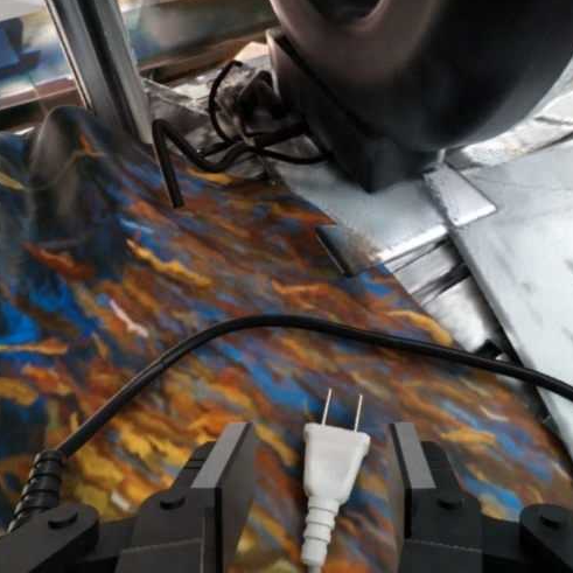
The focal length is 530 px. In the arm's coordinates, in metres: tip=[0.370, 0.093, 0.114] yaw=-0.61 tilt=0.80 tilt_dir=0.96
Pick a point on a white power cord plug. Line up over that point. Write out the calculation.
White power cord plug: pixel (322, 481)
Where the gripper would land: (325, 520)
Offset right in the picture ~ -0.001 m
Offset up in the picture ~ 0.012 m
Picture right, in the arm's axes = (cos(yaw), sin(yaw)) = (cos(-0.61), sin(-0.61)) = (0.820, -0.573)
Picture up, in the arm's axes = (-sin(yaw), cos(yaw)) = (0.573, 0.820)
Move = offset right * picture right + offset up * picture up = -0.001 * (0.820, -0.573) + 0.012 * (0.573, 0.820) = (0.006, 0.010) m
Goal = tip + move = (0.370, 0.093) + (0.006, 0.010) = (0.376, 0.103) m
Length of the move = sqrt(0.006**2 + 0.010**2) = 0.012 m
Already lined up (within 0.02 m)? 0.012 < 0.02, so yes
